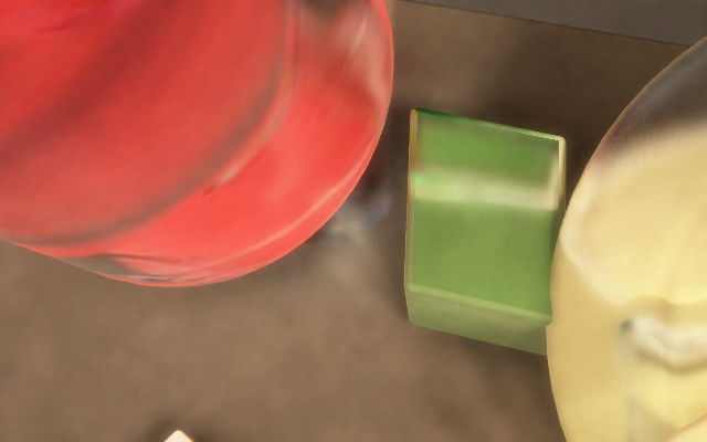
**Question:** Along the viewing direction, how far away is the small green box at (467,264), in cm?
**Answer:** 33.2

**Question:** the spot at (10,49) vs the spot at (312,111), which is further away
**Answer:** spot at (312,111)

**Question:** Report the depth value at the spot at (417,197). Answer in cm.
**Answer:** 33.8

**Question:** Depth to the spot at (566,430), please. Answer in cm.
**Answer:** 32.9

**Question:** How far from the camera would you say the spot at (545,300) is, in cm?
**Answer:** 32.8

**Question:** What's nearer the camera in this picture, the spot at (33,4) or the spot at (31,240)?
**Answer:** spot at (33,4)

